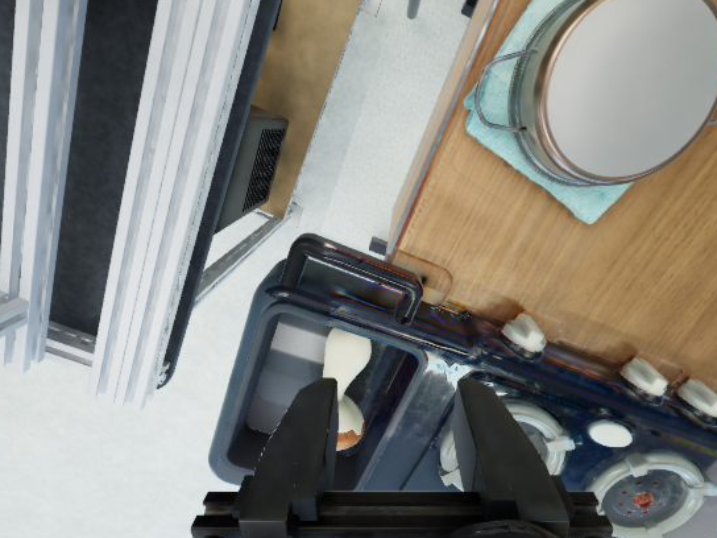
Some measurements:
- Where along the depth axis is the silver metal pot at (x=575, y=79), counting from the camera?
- 172 millimeters
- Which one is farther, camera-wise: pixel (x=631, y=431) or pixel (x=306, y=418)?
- pixel (x=631, y=431)
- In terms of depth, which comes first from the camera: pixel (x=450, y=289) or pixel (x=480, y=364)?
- pixel (x=480, y=364)
